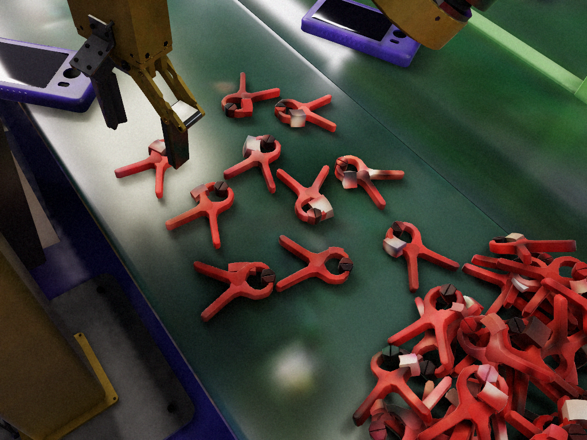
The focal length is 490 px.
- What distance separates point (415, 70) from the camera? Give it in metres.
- I'd say 0.814m.
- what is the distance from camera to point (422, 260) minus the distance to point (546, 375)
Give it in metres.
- Close to 0.155m.
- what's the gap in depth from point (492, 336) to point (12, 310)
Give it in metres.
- Close to 0.203m.
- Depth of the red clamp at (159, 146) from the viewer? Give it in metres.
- I'd estimate 0.643m.
